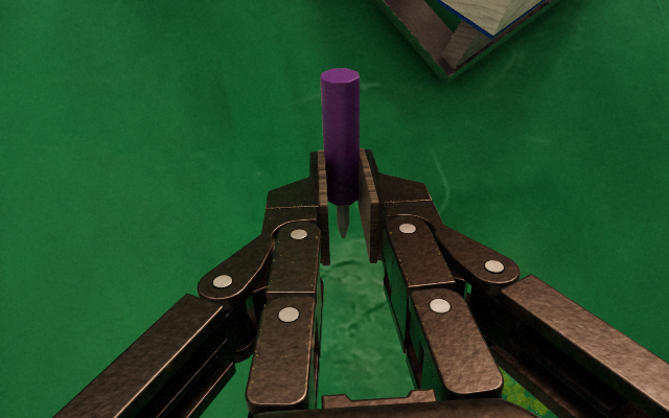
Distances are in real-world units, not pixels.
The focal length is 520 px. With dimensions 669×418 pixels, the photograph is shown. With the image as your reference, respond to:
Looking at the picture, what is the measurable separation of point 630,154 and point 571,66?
6.4 centimetres

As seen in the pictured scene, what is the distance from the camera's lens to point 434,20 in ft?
1.030

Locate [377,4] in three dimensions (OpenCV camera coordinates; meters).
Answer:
(0.028, -0.130, 0.329)

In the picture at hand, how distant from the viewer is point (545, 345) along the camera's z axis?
101 mm

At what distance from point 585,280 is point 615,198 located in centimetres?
5.3

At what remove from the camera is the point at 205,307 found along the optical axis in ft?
0.331

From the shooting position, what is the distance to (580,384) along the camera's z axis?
0.093m

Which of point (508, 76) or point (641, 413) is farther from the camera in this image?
point (508, 76)

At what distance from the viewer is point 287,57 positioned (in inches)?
12.94

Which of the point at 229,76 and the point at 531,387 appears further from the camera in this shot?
the point at 229,76

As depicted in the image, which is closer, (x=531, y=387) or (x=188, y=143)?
(x=531, y=387)

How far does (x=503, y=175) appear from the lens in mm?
309

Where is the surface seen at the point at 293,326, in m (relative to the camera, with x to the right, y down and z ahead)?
(-0.008, 0.022, 0.096)

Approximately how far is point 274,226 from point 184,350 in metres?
0.041

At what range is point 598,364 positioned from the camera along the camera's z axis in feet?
0.285

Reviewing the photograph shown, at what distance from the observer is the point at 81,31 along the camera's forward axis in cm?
33.8

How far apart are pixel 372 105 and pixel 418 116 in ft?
0.096
